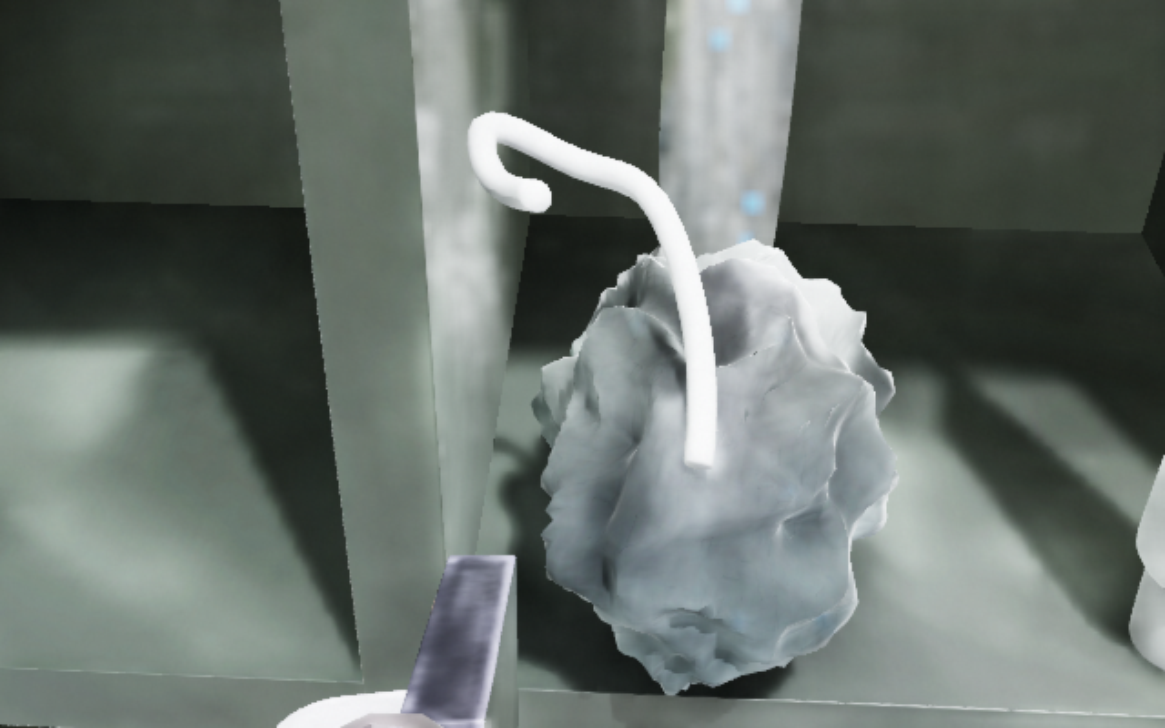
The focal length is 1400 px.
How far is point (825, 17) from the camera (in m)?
0.407
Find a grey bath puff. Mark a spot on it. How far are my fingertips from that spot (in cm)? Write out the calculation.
Where the fingertips would meet: at (877, 593), depth ≈ 16.7 cm
Grey bath puff: at (710, 375), depth ≈ 24.4 cm
Ahead = object depth - fingertip depth = 24.4 - 16.7 = 7.7 cm
Right of the fingertips ≈ -1.3 cm
Down from the fingertips ≈ -2.5 cm
Straight-line distance = √(ahead² + right² + down²) = √(7.7² + (-1.3)² + (-2.5)²) = 8.2 cm
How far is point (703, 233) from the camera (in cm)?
35.8
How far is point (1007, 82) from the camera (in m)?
0.416
